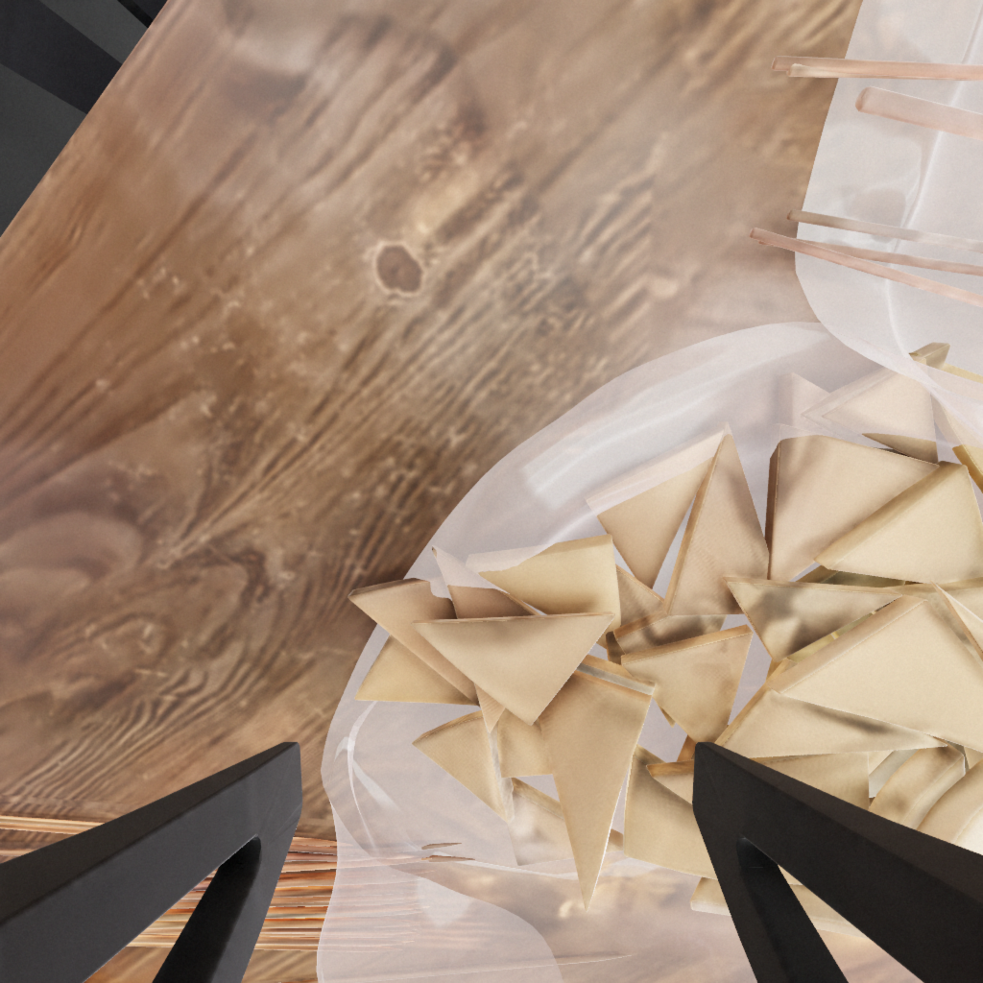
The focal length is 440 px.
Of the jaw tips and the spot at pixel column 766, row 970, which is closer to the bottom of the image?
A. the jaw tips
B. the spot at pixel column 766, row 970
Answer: B
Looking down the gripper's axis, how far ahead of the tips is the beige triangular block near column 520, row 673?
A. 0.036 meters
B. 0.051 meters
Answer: B
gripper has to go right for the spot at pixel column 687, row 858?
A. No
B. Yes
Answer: B
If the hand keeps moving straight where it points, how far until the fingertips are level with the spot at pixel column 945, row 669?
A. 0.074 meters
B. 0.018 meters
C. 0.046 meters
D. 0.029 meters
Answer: D
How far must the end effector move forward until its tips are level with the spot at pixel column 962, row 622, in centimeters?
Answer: 2.9 centimeters
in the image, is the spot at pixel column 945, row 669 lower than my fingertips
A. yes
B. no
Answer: B
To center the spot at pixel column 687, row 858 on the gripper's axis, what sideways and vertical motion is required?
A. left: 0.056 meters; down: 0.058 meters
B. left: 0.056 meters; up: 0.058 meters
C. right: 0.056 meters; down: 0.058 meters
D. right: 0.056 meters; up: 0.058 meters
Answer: C
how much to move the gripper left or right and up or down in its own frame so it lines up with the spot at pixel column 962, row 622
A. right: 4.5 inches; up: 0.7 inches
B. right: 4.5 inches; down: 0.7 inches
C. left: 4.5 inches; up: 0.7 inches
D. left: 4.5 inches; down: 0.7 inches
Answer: A
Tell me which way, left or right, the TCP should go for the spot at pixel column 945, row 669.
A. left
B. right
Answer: B
